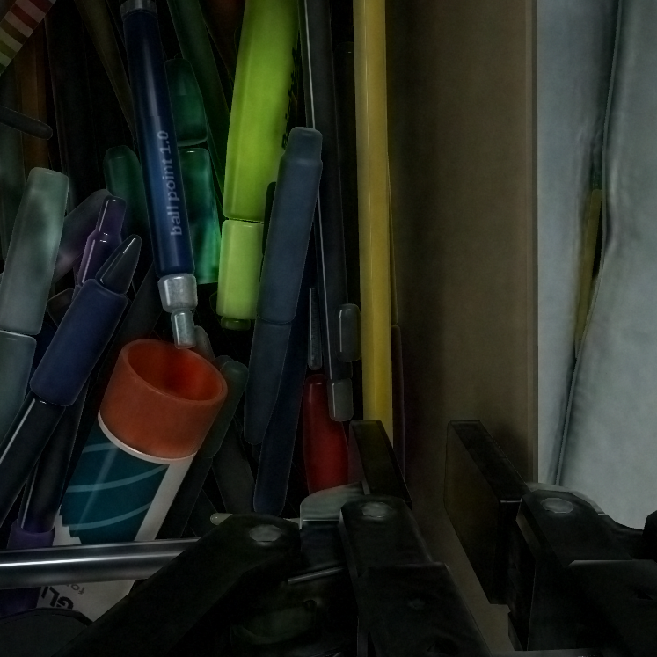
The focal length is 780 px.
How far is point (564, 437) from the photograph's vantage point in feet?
2.165

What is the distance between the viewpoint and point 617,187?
589 millimetres

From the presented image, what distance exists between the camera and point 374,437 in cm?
15.8

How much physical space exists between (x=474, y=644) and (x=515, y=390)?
0.084 m

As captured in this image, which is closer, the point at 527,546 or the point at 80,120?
the point at 527,546

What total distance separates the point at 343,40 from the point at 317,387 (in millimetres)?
87

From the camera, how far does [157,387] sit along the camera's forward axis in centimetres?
19.7

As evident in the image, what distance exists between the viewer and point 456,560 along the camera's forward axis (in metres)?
0.201

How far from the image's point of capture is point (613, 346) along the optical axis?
61.4 cm

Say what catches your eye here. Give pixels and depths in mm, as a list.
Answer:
- blue-grey pen (271, 332): 189 mm
- glue stick (152, 456): 179 mm

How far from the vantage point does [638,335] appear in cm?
60.0

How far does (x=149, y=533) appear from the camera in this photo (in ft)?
0.634

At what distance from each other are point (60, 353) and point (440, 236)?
9.4 cm

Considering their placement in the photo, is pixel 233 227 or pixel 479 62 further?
pixel 233 227

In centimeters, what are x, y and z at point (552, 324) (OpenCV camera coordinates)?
(17.9, -0.3, 63.5)

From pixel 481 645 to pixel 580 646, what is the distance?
0.076 ft

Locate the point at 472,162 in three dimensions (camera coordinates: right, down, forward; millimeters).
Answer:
(31, -36, 173)

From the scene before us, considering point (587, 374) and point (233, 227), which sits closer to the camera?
point (233, 227)
